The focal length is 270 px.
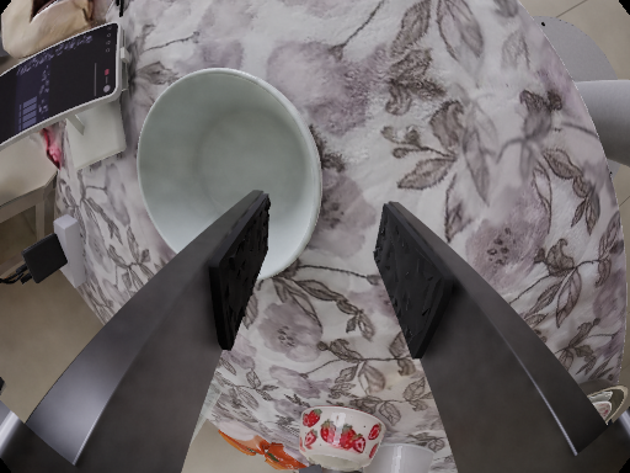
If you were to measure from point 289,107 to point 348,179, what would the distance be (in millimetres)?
70

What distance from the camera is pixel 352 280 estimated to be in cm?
18.8

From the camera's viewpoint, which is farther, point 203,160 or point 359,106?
point 203,160

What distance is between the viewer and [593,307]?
13.7 centimetres

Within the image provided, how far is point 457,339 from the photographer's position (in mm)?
40

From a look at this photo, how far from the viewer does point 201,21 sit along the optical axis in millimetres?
131

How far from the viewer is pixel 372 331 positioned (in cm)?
20.5

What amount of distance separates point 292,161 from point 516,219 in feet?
0.485

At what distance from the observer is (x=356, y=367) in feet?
0.756

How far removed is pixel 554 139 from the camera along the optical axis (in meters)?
0.108

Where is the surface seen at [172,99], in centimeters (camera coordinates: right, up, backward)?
(-7.6, 7.4, -11.5)

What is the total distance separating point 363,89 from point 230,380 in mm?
357

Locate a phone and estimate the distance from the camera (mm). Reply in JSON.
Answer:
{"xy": [91, 73], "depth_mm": 129}

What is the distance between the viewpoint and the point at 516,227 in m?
0.139

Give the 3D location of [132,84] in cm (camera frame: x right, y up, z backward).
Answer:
(-15.8, 13.1, -16.4)

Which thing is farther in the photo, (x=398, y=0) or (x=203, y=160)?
(x=203, y=160)

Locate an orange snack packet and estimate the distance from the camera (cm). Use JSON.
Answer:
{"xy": [238, 434], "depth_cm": 38.0}

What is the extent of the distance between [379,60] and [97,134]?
24.7cm

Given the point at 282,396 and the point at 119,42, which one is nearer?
the point at 119,42
